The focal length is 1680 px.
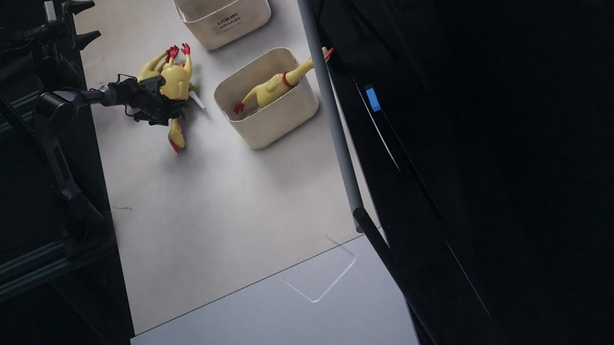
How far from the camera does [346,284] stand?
419.8 cm

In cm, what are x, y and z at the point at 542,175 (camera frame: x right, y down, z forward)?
(71.7, 1.0, 511.7)

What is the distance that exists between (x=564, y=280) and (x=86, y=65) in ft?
5.108

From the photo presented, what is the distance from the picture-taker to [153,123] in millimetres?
4663

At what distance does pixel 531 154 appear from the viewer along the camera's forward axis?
5.181 meters

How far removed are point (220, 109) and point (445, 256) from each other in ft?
3.155

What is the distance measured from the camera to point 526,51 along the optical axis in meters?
5.435

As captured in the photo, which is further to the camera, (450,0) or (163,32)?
(450,0)

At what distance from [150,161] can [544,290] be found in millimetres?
1199

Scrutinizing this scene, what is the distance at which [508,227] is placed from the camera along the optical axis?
5.052m

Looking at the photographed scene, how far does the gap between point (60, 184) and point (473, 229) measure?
1341mm

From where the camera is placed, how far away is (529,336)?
4800 mm

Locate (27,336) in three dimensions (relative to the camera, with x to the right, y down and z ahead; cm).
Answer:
(-83.3, 48.9, 501.4)

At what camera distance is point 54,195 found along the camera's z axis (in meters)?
4.506

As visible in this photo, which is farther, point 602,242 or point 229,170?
point 602,242

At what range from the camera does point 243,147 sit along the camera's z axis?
460.5 centimetres

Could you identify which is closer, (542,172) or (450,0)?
(542,172)
